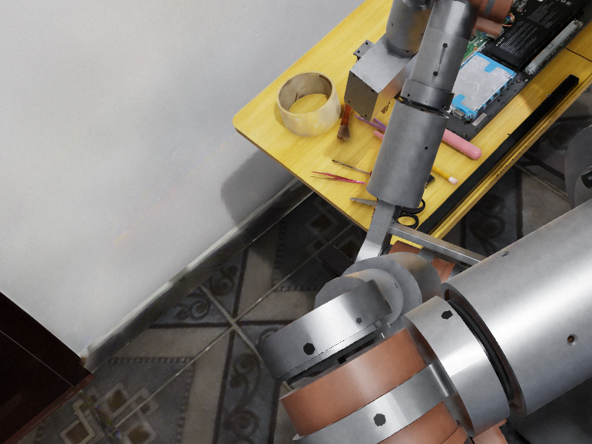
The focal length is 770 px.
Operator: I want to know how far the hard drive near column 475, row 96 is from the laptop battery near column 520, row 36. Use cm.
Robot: 12.8cm
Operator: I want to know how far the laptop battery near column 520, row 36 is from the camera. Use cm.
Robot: 115.3cm
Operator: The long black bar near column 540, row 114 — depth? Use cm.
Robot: 108.2cm
